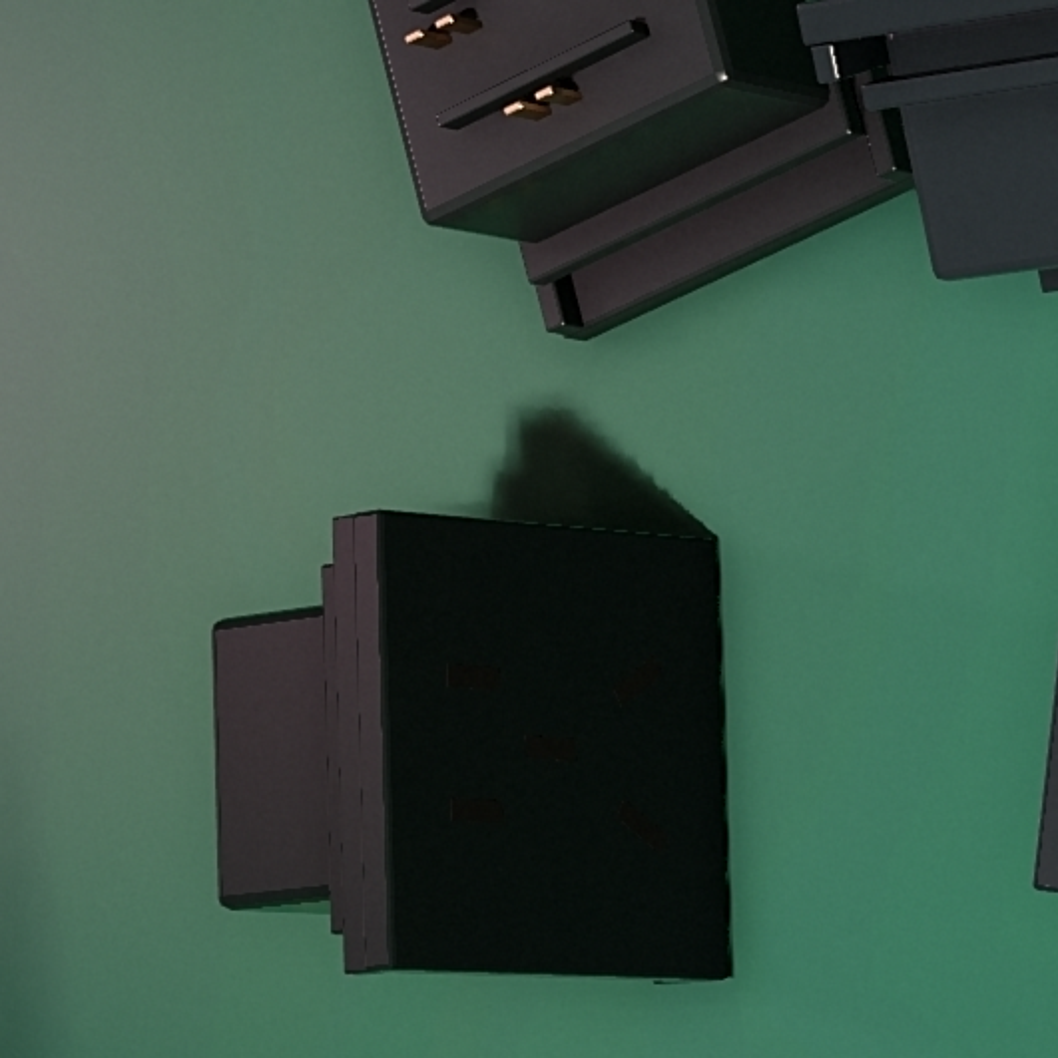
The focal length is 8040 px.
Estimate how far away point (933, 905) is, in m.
0.766
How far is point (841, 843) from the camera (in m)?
0.772
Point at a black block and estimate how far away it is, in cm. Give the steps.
Pixel: (574, 730)
Edge pixels: (215, 746), (720, 746)
Apparent span = 720 - 215 = 505 px
True span ≈ 4.9 cm
Depth = focal length × true span / apparent span = 8040 × 4.9 / 505 = 78.0 cm
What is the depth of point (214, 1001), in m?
0.814
